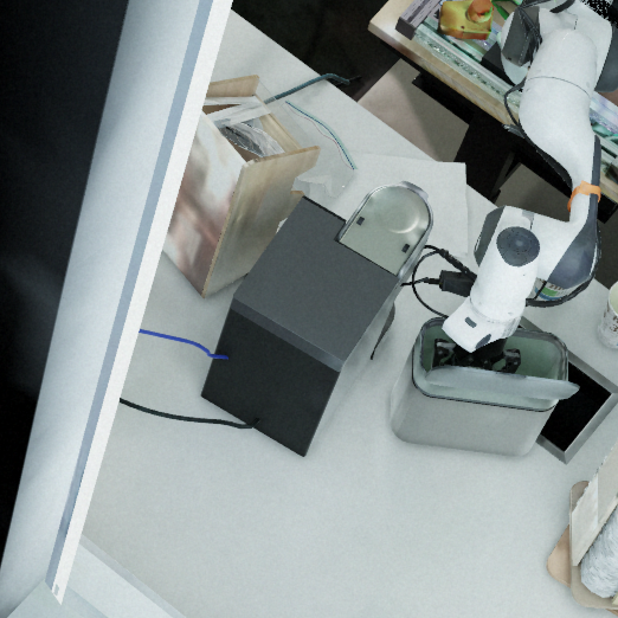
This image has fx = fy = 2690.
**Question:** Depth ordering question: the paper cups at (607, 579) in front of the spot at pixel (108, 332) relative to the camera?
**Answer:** No

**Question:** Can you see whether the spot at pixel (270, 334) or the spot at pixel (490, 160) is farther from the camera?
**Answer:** I think the spot at pixel (490, 160).

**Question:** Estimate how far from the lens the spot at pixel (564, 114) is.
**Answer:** Looks like 424 centimetres.

